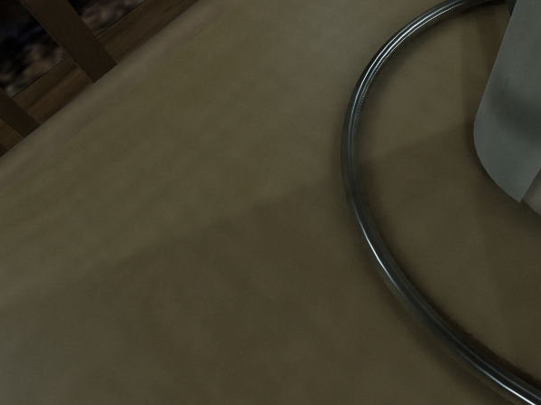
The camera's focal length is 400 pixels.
The chair at pixel (x=55, y=12) appears at a camera distance of 38.0cm.
Pixel (x=517, y=59) appears at a camera distance of 6.9cm.
Pixel (x=401, y=113) appears at a camera distance of 12.0cm.
